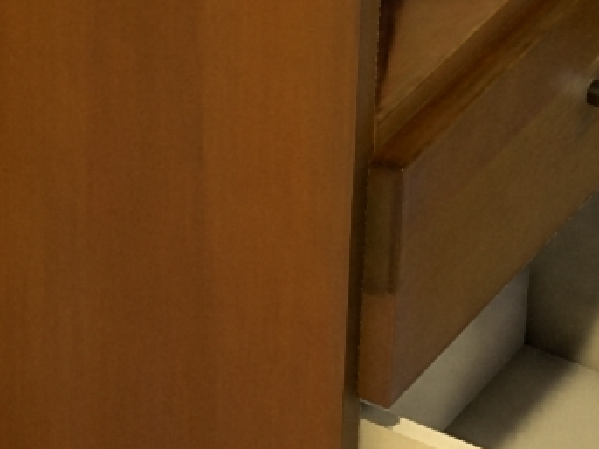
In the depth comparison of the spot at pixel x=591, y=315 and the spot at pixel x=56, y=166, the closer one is the spot at pixel x=56, y=166.
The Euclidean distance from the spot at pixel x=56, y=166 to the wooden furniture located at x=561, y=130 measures 0.2 meters.
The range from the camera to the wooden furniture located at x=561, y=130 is 1.7 meters.
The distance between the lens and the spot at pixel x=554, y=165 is 1.7 meters.
